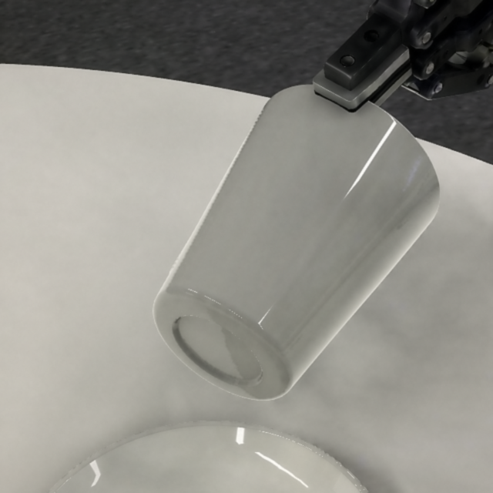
What's the overall length of the white mug?
(1) 273 mm
(2) 129 mm
=> 2
Checking: how far is the white mug from my camera right now?
(1) 888 mm
(2) 1681 mm
(3) 469 mm
=> 3
Is the white mug's width under 150 mm?
(1) Yes
(2) No
=> 1
